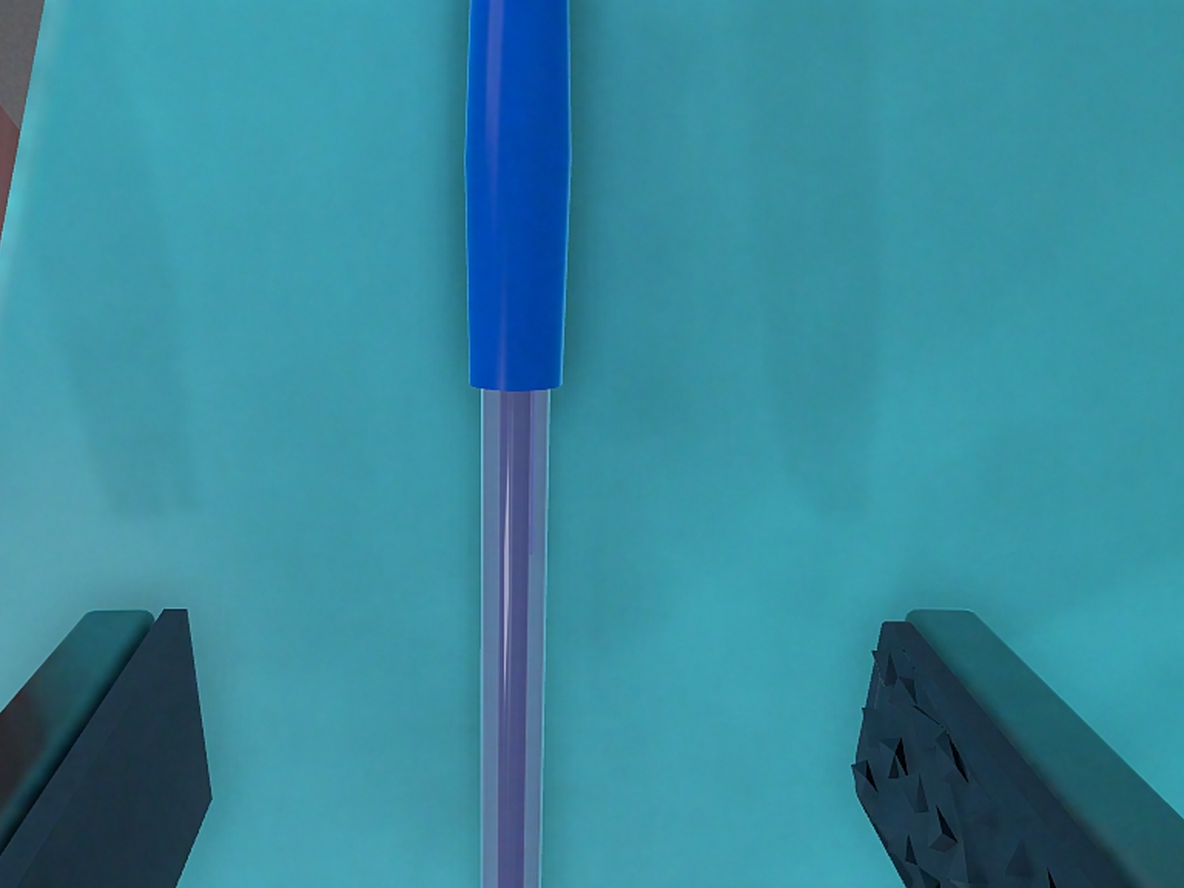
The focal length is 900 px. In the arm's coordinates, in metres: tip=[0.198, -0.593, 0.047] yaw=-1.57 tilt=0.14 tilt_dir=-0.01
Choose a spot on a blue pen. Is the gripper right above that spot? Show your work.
Blue pen: at (517, 484)
Spot straight below the gripper: (526, 672)
Offset right in the picture ≈ 0.000 m
Offset up in the picture ≈ 0.019 m
Picture right, in the arm's axes = (cos(yaw), sin(yaw)) = (cos(-1.57), sin(-1.57)) = (0.001, -1.000)
Picture up, in the arm's axes = (-sin(yaw), cos(yaw)) = (1.000, 0.001)
Move = offset right * picture right + offset up * picture up = 0.000 * (0.001, -1.000) + 0.019 * (1.000, 0.001) = (0.019, 0.000) m
Target = tip + move = (0.198, -0.593) + (0.019, 0.000) = (0.217, -0.593) m
Distance to move = sqrt(0.019^2 + 0.000^2) = 0.019 m
Lined up (within 0.02 m)? 0.019 < 0.02, so yes
